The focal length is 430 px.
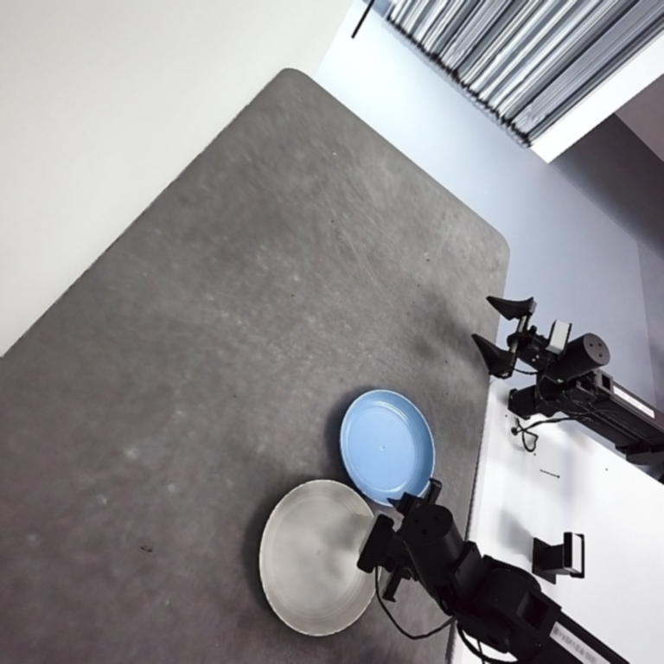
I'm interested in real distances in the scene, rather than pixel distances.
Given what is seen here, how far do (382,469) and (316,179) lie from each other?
0.62 meters

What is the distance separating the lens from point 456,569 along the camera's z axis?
0.44 metres

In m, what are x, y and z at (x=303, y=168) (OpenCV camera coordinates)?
(-0.063, -0.358, 0.929)

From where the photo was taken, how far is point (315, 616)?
1.942 ft

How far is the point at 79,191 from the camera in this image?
1.538 feet

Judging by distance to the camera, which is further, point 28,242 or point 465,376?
point 465,376

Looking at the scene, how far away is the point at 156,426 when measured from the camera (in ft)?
1.95

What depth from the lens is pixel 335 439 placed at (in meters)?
0.72

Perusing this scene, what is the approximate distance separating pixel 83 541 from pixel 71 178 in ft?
1.36

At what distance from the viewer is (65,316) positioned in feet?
1.94

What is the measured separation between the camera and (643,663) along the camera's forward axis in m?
0.85

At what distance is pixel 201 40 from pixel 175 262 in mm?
317

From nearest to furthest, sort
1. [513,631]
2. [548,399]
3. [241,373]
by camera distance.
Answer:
[513,631] < [241,373] < [548,399]

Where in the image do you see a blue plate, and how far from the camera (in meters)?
(379,425), 0.767 meters

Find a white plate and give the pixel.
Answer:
(304, 582)

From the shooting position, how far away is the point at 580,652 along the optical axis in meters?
0.39

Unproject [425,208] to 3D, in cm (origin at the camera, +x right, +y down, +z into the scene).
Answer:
(24.0, -31.5, 109.0)

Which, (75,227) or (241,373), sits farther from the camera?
(241,373)

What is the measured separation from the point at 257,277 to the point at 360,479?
39.1cm
